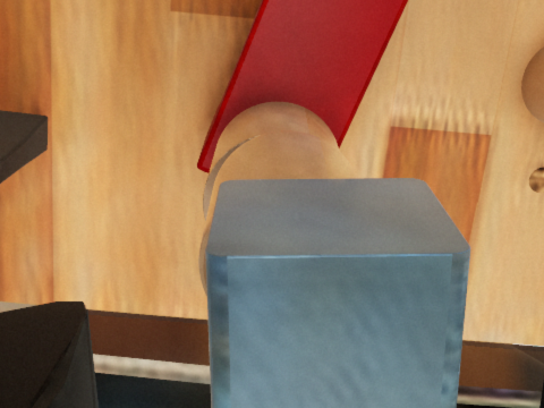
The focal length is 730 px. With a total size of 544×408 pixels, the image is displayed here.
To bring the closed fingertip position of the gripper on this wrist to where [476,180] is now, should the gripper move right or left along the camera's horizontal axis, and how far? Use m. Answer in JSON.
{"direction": "right", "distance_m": 0.051}

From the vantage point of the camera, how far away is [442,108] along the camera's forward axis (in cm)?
19.7

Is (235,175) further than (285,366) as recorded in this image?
Yes

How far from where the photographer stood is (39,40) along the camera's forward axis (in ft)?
0.623

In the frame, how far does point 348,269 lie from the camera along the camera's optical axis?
0.081 metres

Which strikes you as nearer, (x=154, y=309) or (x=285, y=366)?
(x=285, y=366)

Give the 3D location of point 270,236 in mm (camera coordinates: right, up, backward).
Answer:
(0, -4, -86)

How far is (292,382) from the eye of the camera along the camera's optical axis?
8.6 centimetres

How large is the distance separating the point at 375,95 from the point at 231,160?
7.6 centimetres

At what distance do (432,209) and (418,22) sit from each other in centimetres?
10.7

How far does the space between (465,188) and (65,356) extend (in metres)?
0.154

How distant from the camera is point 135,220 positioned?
20.7 centimetres

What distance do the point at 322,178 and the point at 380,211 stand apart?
2.0cm

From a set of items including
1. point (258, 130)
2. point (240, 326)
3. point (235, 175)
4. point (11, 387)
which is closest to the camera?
point (11, 387)

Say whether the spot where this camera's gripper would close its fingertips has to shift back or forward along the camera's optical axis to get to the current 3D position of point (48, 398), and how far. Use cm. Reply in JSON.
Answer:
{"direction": "back", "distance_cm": 2.4}

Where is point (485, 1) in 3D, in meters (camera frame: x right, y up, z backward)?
(0.055, 0.052, -0.187)

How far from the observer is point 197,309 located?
21.7cm

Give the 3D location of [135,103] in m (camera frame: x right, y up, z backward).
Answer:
(-0.037, 0.027, -0.196)

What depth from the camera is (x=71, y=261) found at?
211 millimetres

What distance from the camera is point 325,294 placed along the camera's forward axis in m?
0.082

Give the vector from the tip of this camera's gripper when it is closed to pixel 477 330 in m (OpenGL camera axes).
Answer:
(0.056, -0.017, -0.132)

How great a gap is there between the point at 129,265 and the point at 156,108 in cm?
4.8

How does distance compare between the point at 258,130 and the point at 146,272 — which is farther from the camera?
the point at 146,272

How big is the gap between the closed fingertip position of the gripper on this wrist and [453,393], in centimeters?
1.6

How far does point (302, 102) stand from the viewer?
0.543 feet

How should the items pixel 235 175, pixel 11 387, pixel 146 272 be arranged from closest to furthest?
1. pixel 11 387
2. pixel 235 175
3. pixel 146 272

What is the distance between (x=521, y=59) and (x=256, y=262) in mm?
138
